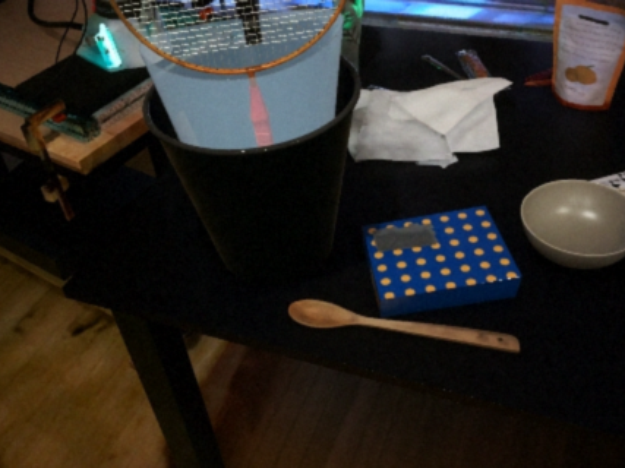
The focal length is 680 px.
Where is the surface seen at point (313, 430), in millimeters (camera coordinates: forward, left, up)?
(1663, -4, -481)

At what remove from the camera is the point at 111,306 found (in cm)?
100.1

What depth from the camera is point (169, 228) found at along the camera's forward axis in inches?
43.47

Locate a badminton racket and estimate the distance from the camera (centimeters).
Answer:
(258, 69), 89.2 centimeters

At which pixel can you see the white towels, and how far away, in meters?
(385, 142), 1.204 meters

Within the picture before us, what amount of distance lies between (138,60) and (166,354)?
63.0cm

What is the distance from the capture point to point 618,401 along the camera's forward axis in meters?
0.796

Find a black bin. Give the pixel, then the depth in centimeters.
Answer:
[245, 214], 86.1 centimeters

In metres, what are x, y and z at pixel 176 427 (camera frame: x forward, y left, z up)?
(1.339, 0.268, -0.382)

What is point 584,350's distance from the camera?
0.855m

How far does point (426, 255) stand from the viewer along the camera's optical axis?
95.1 cm

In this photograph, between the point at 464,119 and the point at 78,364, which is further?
the point at 78,364

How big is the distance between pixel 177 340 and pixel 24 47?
0.938 m

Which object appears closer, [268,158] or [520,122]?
[268,158]

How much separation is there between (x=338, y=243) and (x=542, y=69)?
2.122 feet

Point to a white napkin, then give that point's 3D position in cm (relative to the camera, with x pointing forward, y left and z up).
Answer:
(431,106), at (125.1, -21.8, 23.6)

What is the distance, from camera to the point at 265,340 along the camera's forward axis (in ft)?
2.993

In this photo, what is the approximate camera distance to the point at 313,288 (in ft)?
3.200

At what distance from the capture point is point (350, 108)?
32.15 inches

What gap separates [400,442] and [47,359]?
39.57 inches

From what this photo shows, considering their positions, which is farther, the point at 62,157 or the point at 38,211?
the point at 38,211

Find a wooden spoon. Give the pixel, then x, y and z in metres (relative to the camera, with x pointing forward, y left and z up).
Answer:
(335,318), at (0.923, -0.032, -0.114)

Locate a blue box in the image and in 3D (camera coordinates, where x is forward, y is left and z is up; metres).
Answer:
[466, 275], at (0.915, -0.207, -0.056)
